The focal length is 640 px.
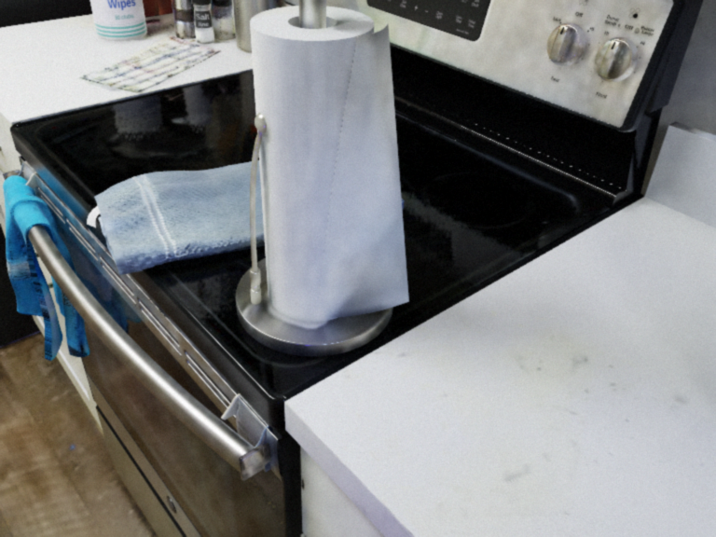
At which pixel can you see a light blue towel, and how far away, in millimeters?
(171, 210), 794 millimeters

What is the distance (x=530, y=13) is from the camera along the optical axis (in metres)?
0.858

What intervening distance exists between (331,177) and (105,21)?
105.5cm

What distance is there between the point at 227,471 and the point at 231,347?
24.3 centimetres

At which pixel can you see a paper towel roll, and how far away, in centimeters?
(248,311), 65.7 centimeters

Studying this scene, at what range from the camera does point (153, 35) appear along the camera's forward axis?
1431 mm

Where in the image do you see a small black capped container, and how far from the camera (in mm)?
(201, 30), 1376 mm

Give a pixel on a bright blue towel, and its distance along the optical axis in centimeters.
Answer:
(25,279), 108.7 centimeters

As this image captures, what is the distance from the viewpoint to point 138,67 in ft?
4.108

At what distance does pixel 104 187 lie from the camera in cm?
88.5

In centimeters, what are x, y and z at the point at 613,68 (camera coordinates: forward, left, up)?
(78.2, -31.2, 24.4)

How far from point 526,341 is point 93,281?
2.208 ft

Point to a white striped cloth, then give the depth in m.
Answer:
(134, 71), 1.232 m

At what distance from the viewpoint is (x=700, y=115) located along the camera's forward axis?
2.790 feet

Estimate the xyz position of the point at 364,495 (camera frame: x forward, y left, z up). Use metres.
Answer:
(0.519, -0.006, -0.184)

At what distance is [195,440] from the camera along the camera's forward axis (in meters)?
0.870

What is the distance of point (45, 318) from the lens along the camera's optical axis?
1.028m

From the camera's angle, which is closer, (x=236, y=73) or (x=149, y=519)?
(x=236, y=73)

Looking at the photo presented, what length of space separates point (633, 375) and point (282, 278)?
0.356 m

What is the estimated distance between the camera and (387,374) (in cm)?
61.3

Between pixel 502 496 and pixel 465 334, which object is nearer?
pixel 502 496
